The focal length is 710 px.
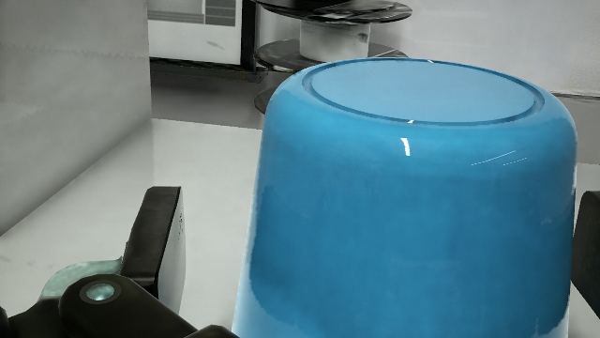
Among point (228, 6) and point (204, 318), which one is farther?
point (228, 6)

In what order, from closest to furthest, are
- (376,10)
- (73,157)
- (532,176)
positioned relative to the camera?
(532,176) → (73,157) → (376,10)

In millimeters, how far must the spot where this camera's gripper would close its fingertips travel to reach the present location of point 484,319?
55

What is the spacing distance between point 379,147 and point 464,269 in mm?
24

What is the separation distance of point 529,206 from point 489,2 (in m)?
1.051

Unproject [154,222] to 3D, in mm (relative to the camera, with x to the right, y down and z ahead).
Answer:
(-27, 10, 131)

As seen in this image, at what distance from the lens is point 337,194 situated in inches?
4.47

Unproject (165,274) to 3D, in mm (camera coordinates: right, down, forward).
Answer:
(-23, 18, 123)

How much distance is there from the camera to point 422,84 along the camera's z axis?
0.440 feet

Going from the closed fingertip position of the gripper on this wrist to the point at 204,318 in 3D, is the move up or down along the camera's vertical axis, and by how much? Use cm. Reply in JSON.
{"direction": "down", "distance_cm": 3.6}

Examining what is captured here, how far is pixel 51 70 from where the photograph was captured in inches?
10.58

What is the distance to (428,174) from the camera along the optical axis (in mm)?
108

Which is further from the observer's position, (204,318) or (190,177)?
(190,177)

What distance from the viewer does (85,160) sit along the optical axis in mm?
304

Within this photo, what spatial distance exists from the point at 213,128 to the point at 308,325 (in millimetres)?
248

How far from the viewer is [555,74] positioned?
3.671ft

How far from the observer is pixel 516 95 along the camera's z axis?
0.130m

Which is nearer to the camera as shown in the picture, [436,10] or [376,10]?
[376,10]

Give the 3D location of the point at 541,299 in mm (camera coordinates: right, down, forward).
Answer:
(41, 22, 121)

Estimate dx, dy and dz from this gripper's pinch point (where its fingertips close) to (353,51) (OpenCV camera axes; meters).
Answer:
(0.052, -0.159, 0.755)

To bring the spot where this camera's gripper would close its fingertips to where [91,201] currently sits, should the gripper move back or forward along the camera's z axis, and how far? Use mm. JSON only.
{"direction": "forward", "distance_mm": 110}

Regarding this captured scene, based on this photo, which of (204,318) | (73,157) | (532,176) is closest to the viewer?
(532,176)

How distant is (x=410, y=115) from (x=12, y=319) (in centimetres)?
6.9

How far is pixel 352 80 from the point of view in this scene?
13.5 cm

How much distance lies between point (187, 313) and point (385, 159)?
0.118m

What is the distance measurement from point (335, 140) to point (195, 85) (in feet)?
3.799

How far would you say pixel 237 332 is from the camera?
0.142 m
